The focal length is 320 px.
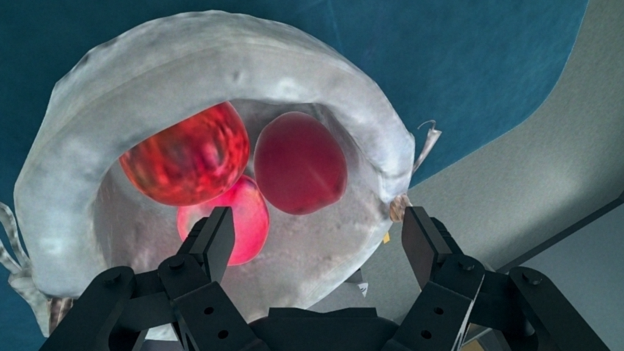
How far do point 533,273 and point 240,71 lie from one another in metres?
0.121

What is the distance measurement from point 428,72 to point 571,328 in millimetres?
269

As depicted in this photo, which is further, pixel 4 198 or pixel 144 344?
pixel 144 344

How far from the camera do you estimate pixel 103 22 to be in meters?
0.183

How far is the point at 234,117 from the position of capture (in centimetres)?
19.6

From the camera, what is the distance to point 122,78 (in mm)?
109

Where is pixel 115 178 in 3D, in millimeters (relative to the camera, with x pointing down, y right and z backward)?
(2, -146, -235)

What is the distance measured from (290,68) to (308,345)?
0.097m

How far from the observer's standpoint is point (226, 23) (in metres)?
0.128

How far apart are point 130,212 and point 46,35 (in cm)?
12.5

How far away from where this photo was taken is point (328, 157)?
21.0cm

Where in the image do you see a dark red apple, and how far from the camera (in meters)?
(285,147), 0.208 meters

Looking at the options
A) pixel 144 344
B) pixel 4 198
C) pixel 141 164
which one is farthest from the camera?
pixel 144 344

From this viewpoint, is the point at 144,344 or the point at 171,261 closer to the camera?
the point at 171,261

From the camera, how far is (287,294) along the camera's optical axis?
0.278 meters

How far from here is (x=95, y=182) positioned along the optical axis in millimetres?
125

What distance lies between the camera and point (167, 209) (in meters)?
0.277

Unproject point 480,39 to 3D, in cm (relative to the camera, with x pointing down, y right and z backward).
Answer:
(-13.2, 16.4, -30.8)
